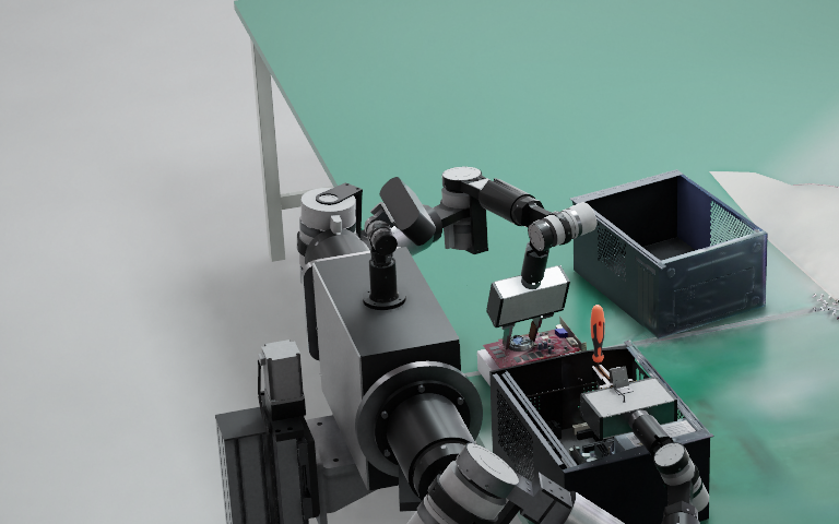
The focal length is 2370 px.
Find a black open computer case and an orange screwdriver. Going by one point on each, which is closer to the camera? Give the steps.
Black open computer case: at (636, 234), depth ≈ 492.8 cm
Orange screwdriver: at (599, 334), depth ≈ 403.8 cm
Comparison: 403.8 < 492.8
Closer: orange screwdriver
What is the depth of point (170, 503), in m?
5.540
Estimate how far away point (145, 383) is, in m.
6.023
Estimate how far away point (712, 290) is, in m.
4.645
